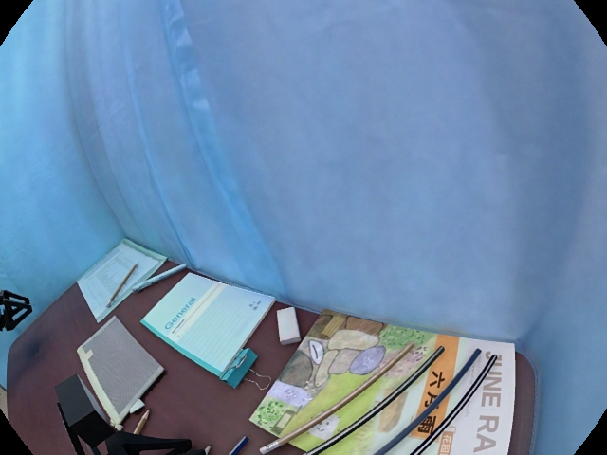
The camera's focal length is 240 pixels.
Which of the document folder located at 120,260 or the dark striped pencil located at 413,378 is the shorter distance from the camera? Answer: The dark striped pencil.
distance camera the mesh pen pouch located at 115,369 Answer: 24.7 centimetres.
At what distance from the camera does pixel 489,321 appear? Answer: 19.2 centimetres.
